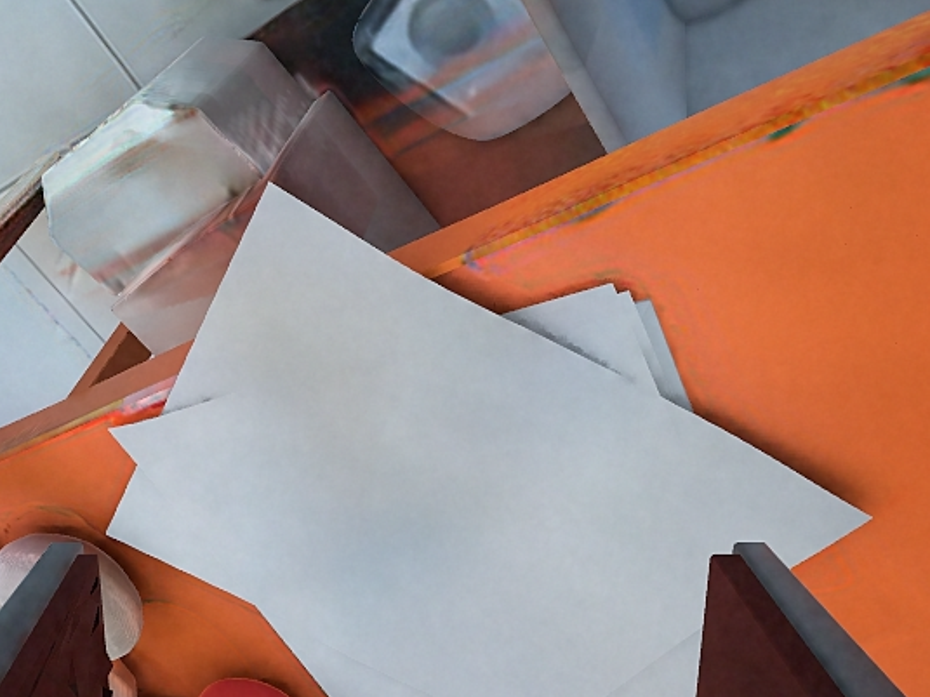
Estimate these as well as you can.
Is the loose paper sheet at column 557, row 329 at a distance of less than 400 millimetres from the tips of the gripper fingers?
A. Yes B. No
A
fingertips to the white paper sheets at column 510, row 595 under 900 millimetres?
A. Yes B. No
A
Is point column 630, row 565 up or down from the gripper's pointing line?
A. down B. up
A
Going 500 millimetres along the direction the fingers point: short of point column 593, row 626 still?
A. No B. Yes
A
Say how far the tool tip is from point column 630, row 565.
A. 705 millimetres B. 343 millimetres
B
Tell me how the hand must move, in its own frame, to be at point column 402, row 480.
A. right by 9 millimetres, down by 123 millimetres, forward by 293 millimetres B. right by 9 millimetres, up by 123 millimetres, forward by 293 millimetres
A
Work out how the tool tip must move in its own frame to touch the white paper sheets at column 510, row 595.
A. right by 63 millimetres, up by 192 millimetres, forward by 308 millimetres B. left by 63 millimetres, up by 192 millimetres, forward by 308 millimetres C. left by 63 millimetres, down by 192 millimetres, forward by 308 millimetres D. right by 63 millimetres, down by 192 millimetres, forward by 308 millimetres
D
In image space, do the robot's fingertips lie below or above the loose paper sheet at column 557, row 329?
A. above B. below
B
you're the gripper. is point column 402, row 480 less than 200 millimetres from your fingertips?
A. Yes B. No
B
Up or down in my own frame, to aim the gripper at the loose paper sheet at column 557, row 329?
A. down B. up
A
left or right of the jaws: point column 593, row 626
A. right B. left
A
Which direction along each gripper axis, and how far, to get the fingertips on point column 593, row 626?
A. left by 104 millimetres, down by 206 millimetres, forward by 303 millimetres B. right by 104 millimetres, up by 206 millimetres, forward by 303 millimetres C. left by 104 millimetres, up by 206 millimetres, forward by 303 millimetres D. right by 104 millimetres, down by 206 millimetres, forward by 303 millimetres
D
